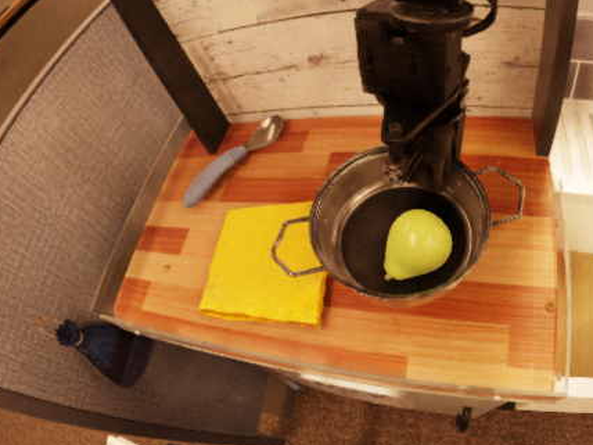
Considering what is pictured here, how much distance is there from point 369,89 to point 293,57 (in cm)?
16.6

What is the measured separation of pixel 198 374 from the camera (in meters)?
0.517

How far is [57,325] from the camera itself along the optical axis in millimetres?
330

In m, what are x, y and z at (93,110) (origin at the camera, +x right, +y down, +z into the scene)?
(-0.220, -0.122, 0.373)

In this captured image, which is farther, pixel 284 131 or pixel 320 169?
pixel 284 131

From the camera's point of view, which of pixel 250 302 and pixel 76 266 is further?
pixel 76 266

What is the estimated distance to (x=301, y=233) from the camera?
1.055 feet

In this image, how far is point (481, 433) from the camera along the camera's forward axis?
0.602m

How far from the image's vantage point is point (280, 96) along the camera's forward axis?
38.3cm

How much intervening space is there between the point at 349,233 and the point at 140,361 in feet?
0.931

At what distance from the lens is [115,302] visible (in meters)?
0.365

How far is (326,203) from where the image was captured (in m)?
0.228

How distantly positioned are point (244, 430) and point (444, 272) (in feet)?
1.793

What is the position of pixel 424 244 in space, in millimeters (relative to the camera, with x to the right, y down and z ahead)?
(63, 11, 185)

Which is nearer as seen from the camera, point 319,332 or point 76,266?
point 319,332

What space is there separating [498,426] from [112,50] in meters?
0.854

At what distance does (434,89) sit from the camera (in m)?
0.169
